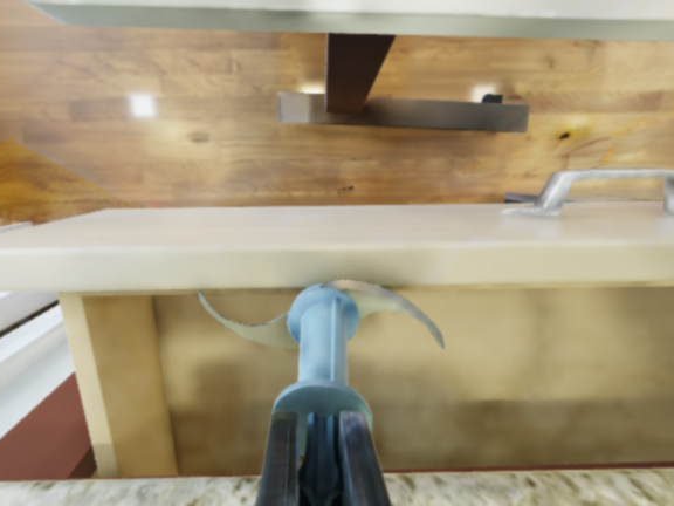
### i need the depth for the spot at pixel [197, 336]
The spot at pixel [197, 336] is at a depth of 23.8cm.

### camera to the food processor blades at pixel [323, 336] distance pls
Seen from the camera, the food processor blades at pixel [323, 336] lies at a depth of 11.0cm.

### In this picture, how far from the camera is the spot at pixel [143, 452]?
The z-distance from the camera to the spot at pixel [143, 452] is 21.1cm.

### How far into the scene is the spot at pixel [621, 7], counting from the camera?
Along the camera's viewing axis, the spot at pixel [621, 7] is 14.2cm out.

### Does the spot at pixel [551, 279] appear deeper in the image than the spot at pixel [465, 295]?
no

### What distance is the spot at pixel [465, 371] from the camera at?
Relative to the camera, the spot at pixel [465, 371] sits at a depth of 26.8cm.

